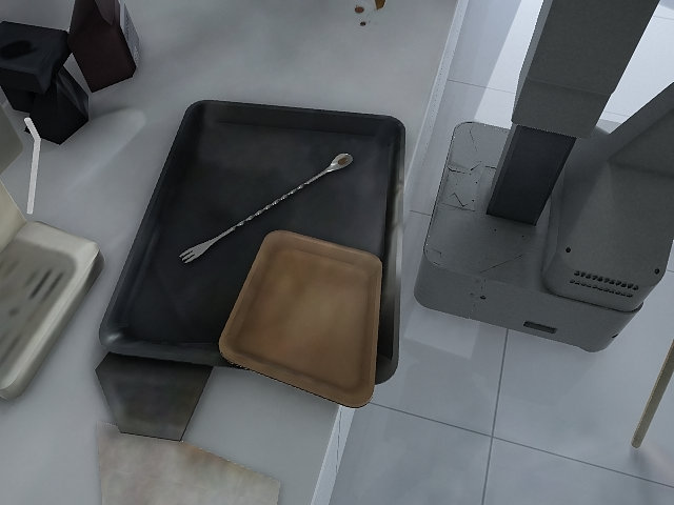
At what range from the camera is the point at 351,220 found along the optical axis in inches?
30.77

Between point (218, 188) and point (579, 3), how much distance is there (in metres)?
0.66

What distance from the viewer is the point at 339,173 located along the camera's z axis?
2.710 feet

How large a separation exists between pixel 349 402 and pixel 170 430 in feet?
0.60

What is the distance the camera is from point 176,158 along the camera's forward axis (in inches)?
32.17

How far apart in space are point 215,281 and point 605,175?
0.93 meters

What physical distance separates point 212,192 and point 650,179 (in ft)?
3.12

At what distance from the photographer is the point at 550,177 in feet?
4.47

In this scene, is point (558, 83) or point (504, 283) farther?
point (504, 283)

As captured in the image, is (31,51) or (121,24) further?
(121,24)

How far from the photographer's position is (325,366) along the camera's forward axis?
0.64 m

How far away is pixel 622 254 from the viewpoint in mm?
1293

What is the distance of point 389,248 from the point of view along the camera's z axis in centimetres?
75.0

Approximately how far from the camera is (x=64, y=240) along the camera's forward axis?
2.374ft

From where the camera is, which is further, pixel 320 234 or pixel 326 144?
pixel 326 144

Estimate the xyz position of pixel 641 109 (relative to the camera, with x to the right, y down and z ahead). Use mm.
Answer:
(620, -290, 1268)

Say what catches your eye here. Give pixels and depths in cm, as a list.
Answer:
- brown rectangular tray [318,315]: 67.7 cm
- black serving tray [236,174]: 82.1 cm
- black angular container [43,86]: 80.0 cm

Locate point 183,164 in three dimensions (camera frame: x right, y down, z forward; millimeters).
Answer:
(-203, -116, 825)
